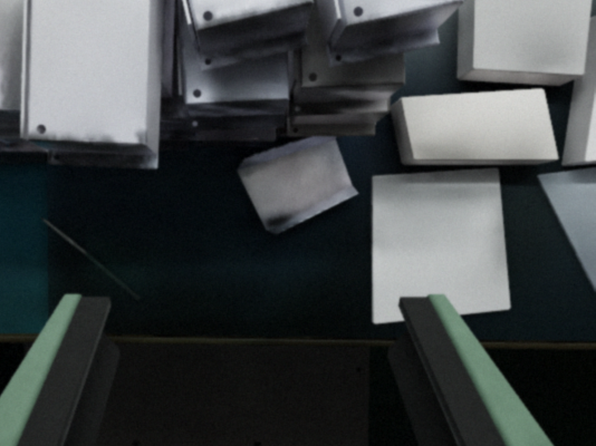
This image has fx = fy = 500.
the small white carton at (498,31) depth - 338 millimeters
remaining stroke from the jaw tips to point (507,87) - 252 millimeters
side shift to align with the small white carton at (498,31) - 172 millimeters to the right
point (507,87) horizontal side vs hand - right
